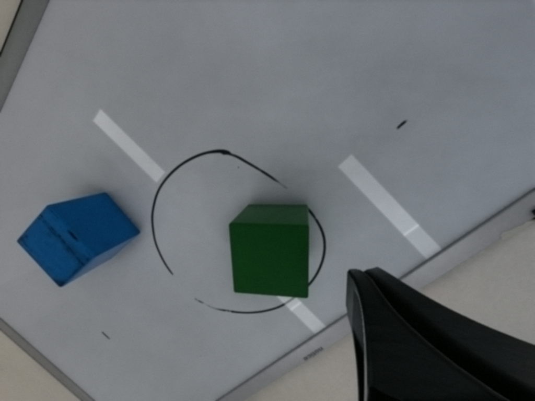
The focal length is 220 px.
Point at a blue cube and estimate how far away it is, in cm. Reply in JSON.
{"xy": [98, 224], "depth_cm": 17.1}
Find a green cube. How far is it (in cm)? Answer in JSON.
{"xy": [265, 266], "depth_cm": 13.4}
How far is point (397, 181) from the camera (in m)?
0.156
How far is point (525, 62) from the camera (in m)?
0.130
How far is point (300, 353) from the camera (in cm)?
20.2
